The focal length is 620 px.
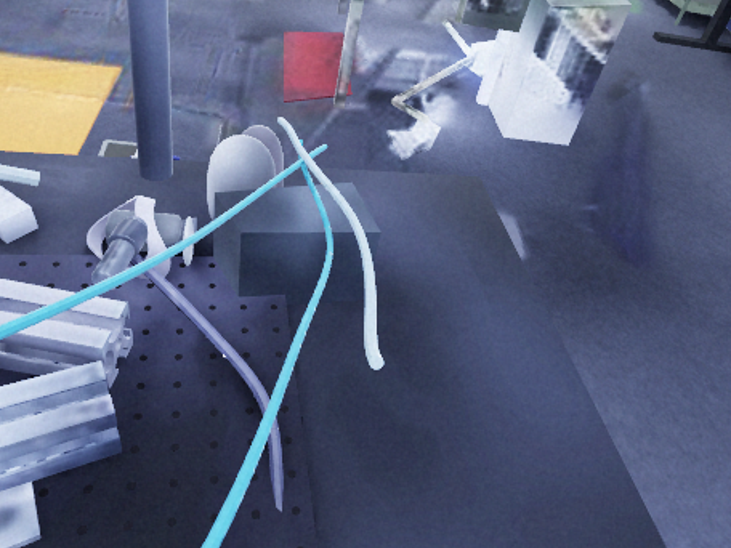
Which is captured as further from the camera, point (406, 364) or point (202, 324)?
point (406, 364)

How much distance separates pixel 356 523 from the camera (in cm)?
41.2

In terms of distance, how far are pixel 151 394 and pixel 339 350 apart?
0.15m

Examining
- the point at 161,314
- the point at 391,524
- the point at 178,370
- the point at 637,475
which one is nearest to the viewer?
the point at 391,524

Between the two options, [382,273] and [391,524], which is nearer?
[391,524]

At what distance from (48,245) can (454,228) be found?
1.316 feet

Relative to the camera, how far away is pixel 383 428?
47.1cm

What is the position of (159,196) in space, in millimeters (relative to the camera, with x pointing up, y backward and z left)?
(79, -627, 209)

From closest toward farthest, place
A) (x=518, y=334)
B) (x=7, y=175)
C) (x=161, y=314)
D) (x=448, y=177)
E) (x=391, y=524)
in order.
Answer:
(x=7, y=175) < (x=391, y=524) < (x=161, y=314) < (x=518, y=334) < (x=448, y=177)

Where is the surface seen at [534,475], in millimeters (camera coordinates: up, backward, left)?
(-150, -464, -127)

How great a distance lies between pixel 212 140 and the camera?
6.588 ft

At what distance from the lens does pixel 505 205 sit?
6.667ft

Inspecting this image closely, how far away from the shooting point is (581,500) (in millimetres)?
455

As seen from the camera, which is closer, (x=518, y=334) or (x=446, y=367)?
(x=446, y=367)

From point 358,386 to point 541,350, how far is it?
180mm

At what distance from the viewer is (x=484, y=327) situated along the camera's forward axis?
22.49 inches

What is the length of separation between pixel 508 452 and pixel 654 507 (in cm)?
101.3

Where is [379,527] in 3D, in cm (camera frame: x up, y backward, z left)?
(-16.9, -41.3, -0.9)

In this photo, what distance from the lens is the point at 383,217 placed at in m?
0.67

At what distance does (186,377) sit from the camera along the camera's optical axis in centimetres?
45.7

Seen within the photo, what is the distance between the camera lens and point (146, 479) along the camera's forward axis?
0.39 metres

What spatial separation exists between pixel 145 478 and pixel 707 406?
1.51 metres

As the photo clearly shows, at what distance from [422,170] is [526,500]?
1.73 metres
